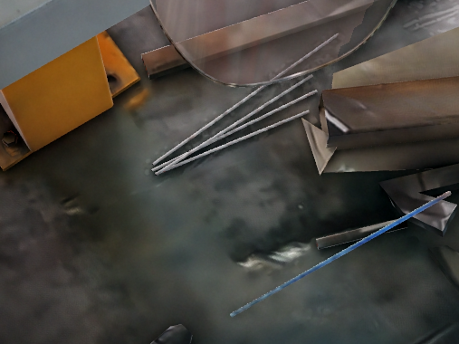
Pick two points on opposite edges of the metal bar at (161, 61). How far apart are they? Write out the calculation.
Actual size ≈ 4.0 cm
Edge pixels: (144, 67), (179, 55)
Apparent size = sqrt((179 - 144)^2 + (67 - 55)^2) = 37 px
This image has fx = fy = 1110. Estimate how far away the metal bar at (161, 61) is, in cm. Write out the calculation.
Depth = focal length * actual size / apparent size = 1110 * 4.0 / 37 = 120.0 cm
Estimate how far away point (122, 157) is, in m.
1.18
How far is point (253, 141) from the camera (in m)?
1.19
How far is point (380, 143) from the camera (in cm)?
119.0
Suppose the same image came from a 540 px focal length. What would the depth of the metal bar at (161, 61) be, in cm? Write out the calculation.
Depth = focal length * actual size / apparent size = 540 * 4.0 / 37 = 58.4 cm
